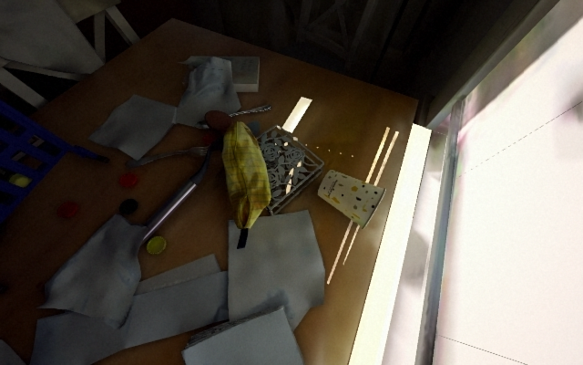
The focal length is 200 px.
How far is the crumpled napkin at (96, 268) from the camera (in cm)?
36.4
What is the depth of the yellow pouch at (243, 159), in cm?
38.0
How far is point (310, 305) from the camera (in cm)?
34.4
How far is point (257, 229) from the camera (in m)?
0.40
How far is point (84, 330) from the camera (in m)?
0.32
